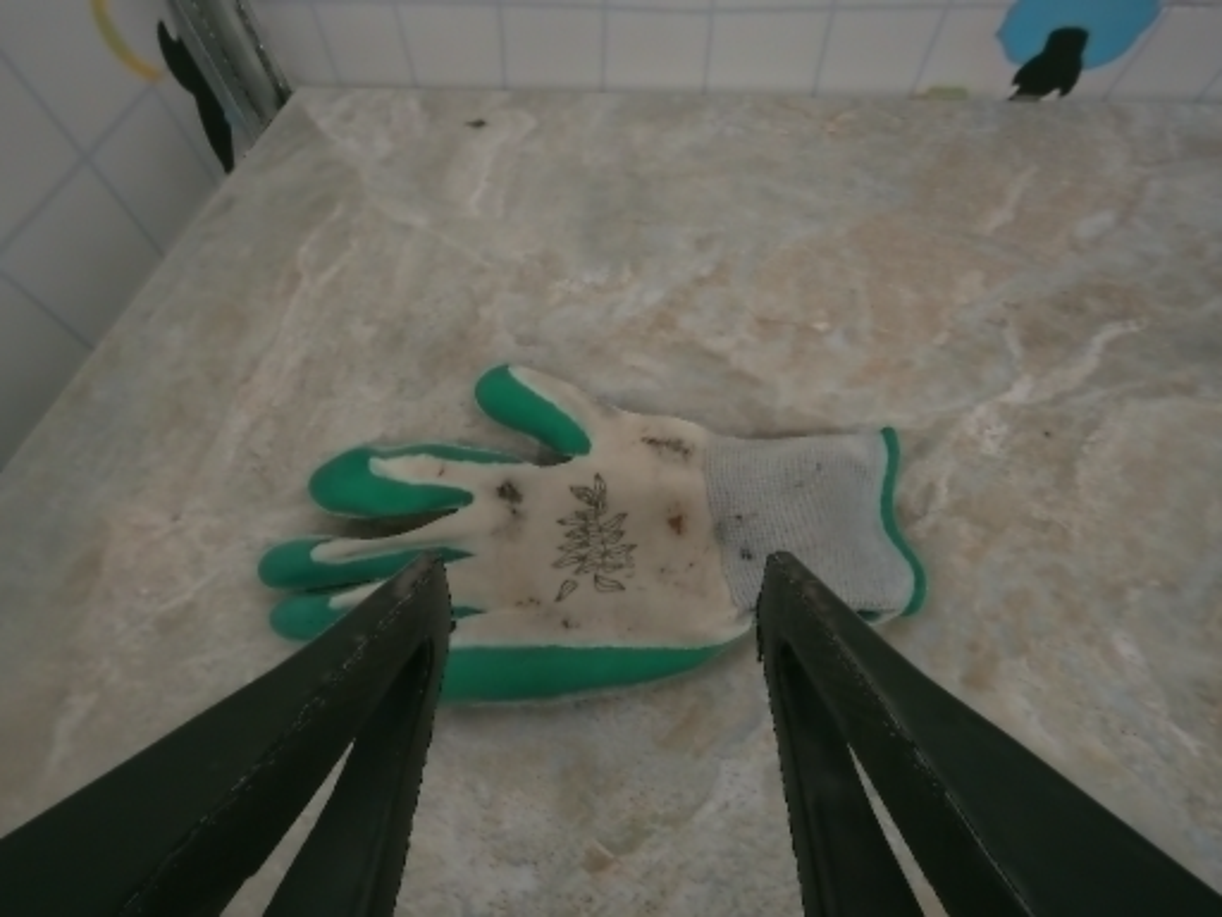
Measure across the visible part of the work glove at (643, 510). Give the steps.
Physical size ≈ 22.2 cm
Edge pixels: (267, 587), (899, 458)
Size in pixels = √((899 − 267)² + (587 − 458)²) = 645 px
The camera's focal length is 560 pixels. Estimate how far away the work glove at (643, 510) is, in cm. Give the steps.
Depth = focal length × physical size / size in pixels = 560 × 22.2 / 645 = 19.3 cm
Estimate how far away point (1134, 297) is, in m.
0.269
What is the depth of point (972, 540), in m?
0.208
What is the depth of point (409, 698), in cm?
8.6
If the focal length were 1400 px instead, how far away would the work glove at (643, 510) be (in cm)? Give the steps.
Depth = focal length × physical size / size in pixels = 1400 × 22.2 / 645 = 48.2 cm
